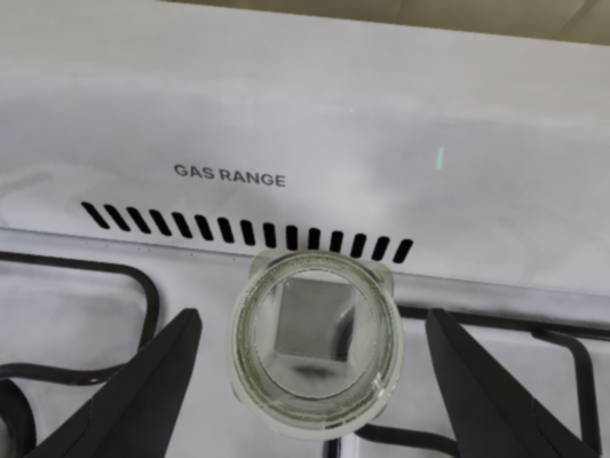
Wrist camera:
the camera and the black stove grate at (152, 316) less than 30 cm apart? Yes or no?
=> Yes
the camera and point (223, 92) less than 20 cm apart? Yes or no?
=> Yes
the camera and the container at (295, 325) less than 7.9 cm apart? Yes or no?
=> No
